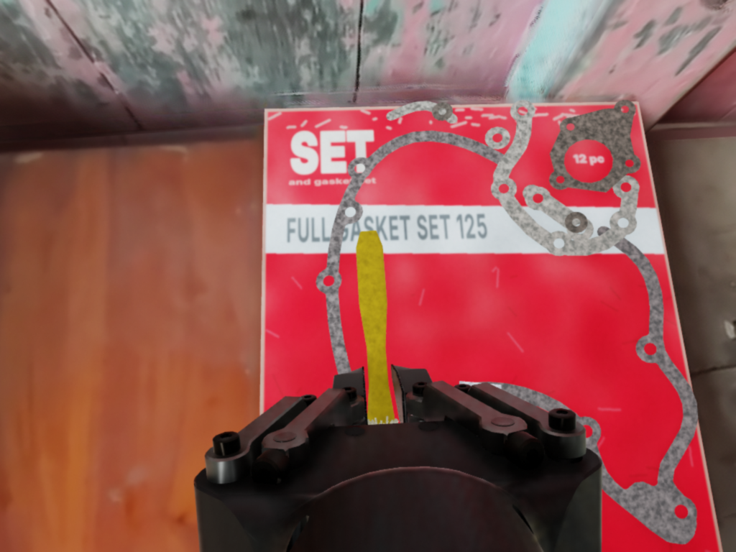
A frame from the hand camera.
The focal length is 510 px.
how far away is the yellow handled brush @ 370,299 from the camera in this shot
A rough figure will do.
9 inches

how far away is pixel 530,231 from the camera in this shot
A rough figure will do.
12 inches

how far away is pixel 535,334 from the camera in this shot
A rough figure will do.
11 inches

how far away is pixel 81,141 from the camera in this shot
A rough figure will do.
12 inches

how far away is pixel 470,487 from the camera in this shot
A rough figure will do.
3 inches

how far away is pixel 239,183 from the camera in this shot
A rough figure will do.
12 inches

